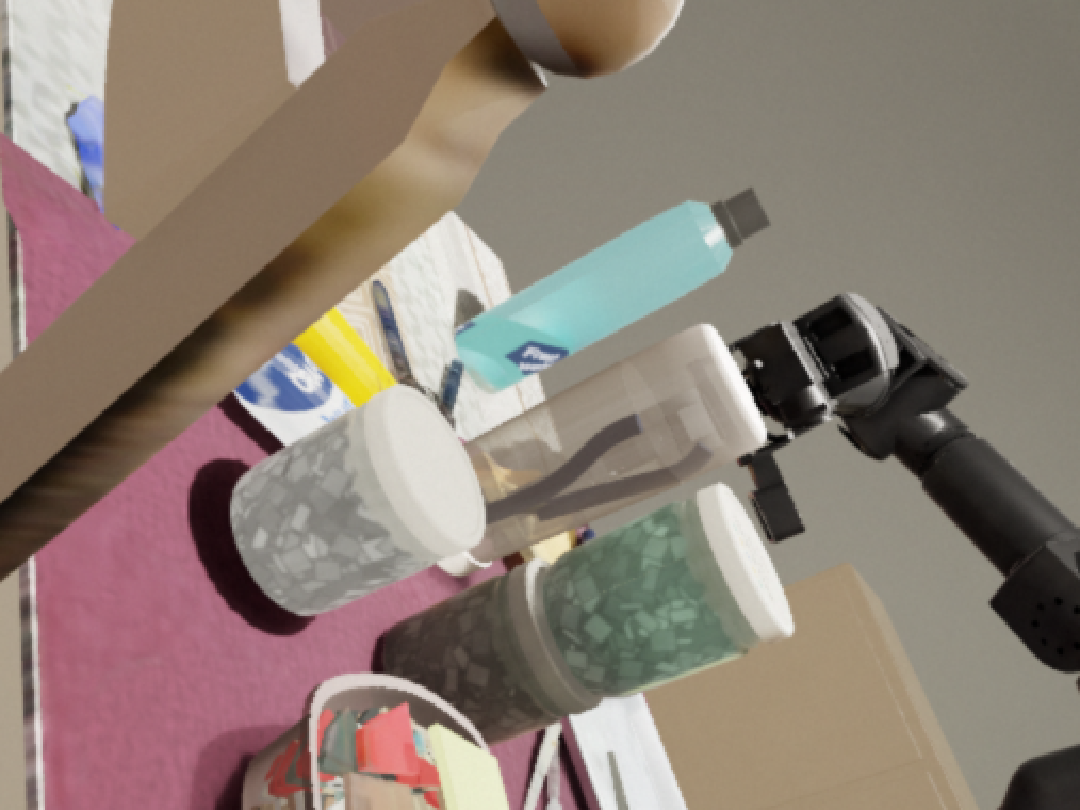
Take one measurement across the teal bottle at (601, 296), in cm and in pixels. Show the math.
Actual span ~ 8.2 cm
Edge pixels: (581, 258), (618, 329)
Span in the image = sqrt((618 - 581)**2 + (329 - 258)**2) = 80 px
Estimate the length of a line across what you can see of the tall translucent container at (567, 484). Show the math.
Actual span ~ 9.5 cm
Edge pixels: (508, 420), (563, 532)
Span in the image = sqrt((563 - 508)**2 + (532 - 420)**2) = 125 px
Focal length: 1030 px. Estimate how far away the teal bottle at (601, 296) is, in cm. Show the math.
Depth = focal length * actual span / span in the image = 1030 * 8.2 / 80 = 105.6 cm
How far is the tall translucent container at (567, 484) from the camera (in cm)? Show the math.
Depth = focal length * actual span / span in the image = 1030 * 9.5 / 125 = 78.3 cm
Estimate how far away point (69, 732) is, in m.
0.425
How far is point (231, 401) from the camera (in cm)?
64.8
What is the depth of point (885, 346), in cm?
89.3
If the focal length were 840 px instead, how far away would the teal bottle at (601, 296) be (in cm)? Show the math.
Depth = focal length * actual span / span in the image = 840 * 8.2 / 80 = 86.1 cm
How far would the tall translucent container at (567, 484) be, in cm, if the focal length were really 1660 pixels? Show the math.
Depth = focal length * actual span / span in the image = 1660 * 9.5 / 125 = 126.2 cm
